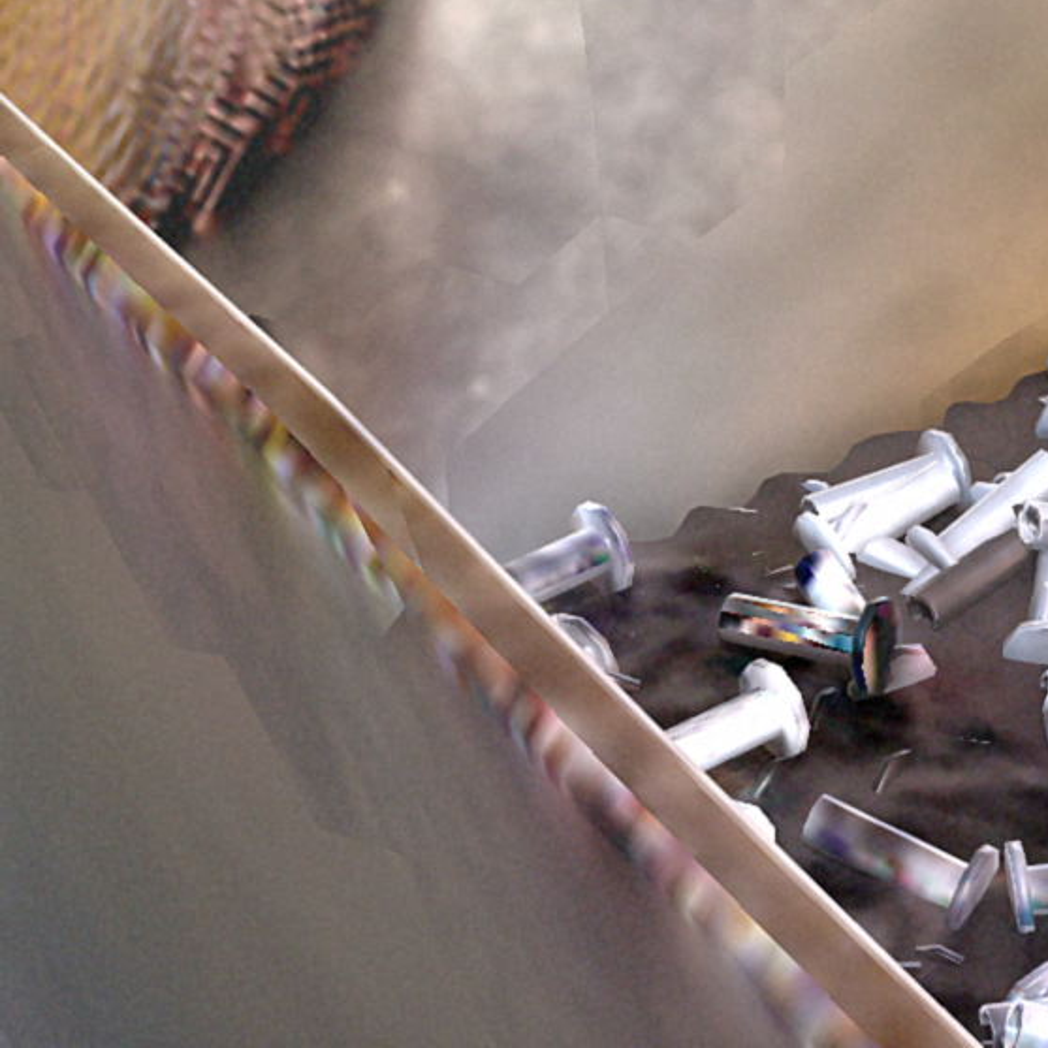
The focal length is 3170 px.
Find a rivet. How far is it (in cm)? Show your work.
Position in the image: (879, 623)
Opposite edges: (724, 602), (893, 649)
Apparent size = √((893 - 724)² + (649 - 602)²) = 175 px
True size ≈ 2.2 cm
Depth = focal length × true size / apparent size = 3170 × 2.2 / 175 = 39.9 cm
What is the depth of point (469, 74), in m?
0.39
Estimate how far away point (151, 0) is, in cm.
36.9
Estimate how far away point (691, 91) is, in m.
0.40
